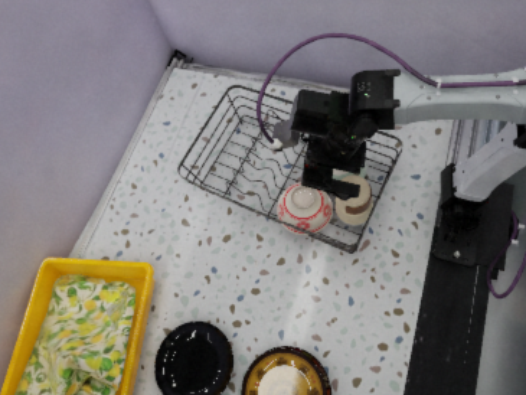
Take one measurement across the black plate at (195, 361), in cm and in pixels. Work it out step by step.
Real span ≈ 15.1 cm
Opposite edges: (154, 365), (233, 365)
Span in pixels = 233 - 154 = 79 px
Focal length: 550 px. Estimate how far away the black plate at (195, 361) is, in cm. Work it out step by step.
Distance from the camera = focal length * real span / span in pixels = 550 * 15.1 / 79 = 105.1 cm
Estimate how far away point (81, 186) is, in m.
1.20
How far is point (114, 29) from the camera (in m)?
1.21
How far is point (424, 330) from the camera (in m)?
0.99
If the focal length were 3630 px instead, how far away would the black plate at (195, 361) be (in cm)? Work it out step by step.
Distance from the camera = focal length * real span / span in pixels = 3630 * 15.1 / 79 = 693.8 cm
